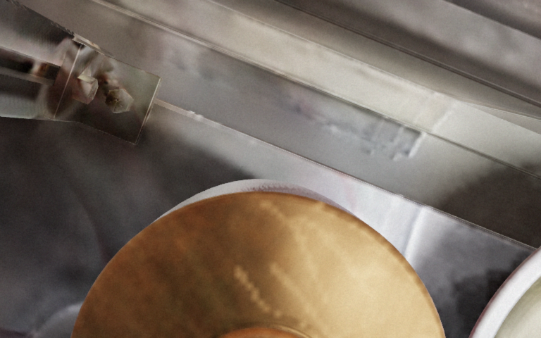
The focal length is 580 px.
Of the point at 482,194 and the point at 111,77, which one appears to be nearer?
the point at 111,77

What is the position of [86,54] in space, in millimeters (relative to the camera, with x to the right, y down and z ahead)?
(-80, -50, 255)

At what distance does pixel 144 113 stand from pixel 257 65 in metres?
0.07

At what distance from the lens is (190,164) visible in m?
0.29

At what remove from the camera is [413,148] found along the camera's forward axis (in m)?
0.32

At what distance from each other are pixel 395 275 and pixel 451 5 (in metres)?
0.17

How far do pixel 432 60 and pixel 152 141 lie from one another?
0.446 feet

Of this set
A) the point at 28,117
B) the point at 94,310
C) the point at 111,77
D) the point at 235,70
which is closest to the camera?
the point at 94,310

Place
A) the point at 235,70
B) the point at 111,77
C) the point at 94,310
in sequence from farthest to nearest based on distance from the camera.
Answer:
the point at 235,70 > the point at 111,77 > the point at 94,310

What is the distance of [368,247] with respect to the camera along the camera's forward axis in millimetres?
116

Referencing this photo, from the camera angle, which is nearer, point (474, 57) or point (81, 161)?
point (474, 57)

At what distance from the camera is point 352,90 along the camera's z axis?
0.31 m

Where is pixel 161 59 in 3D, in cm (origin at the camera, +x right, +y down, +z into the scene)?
(-5.8, -5.8, 31.1)

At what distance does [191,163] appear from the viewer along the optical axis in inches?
11.28

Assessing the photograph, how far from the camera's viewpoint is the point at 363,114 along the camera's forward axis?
0.31 meters

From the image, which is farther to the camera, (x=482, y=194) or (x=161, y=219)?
(x=482, y=194)

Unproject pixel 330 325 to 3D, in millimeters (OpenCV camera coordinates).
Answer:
(11, 29, 106)

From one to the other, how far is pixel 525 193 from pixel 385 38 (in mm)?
132

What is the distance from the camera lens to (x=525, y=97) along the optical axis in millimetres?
249

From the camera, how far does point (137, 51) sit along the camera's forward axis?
311 mm

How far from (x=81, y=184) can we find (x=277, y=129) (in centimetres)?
10.5

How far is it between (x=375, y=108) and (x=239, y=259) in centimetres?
21.4

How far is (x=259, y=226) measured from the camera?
0.11m
